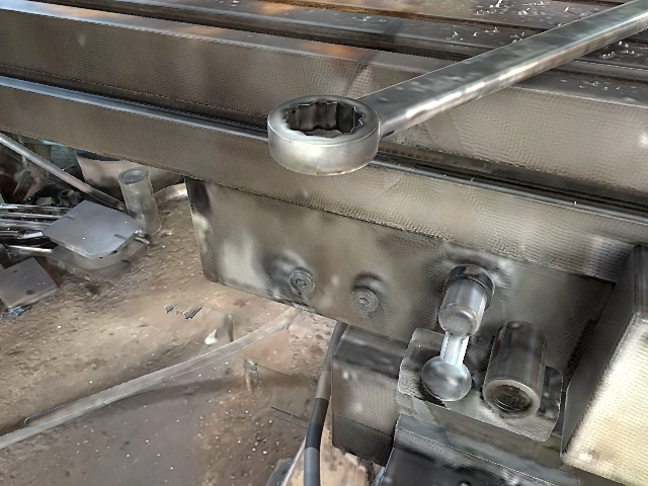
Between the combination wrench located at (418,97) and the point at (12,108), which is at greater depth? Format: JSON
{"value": "point at (12,108)"}
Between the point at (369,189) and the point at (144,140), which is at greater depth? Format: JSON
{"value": "point at (144,140)"}
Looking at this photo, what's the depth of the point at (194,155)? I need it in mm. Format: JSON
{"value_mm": 270}
